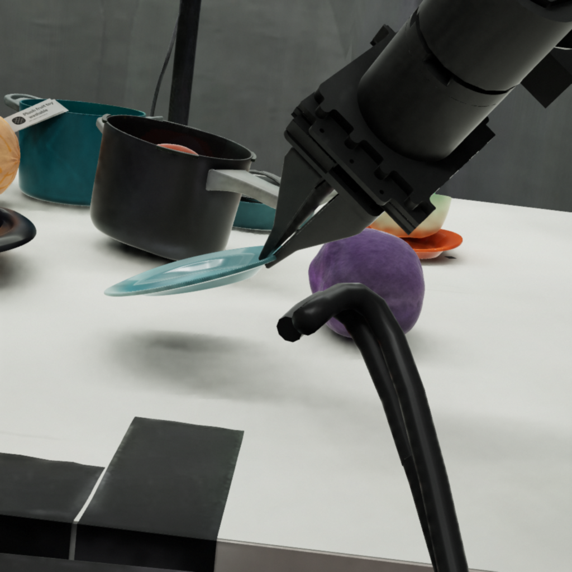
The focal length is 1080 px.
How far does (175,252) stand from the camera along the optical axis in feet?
2.561

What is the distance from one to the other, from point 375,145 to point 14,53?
50.81 inches

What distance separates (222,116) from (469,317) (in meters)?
1.039

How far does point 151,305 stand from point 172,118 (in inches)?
24.40

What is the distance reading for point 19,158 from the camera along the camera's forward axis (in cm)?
90.4

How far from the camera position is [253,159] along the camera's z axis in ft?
2.624

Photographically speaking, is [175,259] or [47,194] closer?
[175,259]

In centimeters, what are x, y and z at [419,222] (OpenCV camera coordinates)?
(6.2, -3.0, 50.2)

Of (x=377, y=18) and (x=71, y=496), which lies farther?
(x=377, y=18)

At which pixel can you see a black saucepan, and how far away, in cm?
(200, 195), 77.0 cm

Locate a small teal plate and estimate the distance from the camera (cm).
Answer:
[168,281], 60.4 cm

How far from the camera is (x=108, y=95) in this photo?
5.607 feet

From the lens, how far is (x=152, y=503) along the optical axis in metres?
0.409

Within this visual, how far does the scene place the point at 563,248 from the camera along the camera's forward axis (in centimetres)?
103.6

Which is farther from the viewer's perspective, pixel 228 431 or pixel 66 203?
pixel 66 203

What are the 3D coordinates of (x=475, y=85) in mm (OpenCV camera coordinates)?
(82, -87, 467)

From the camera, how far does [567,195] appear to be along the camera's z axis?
180.0 centimetres

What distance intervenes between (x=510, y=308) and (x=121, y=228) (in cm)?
28.6

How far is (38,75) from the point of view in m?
1.699
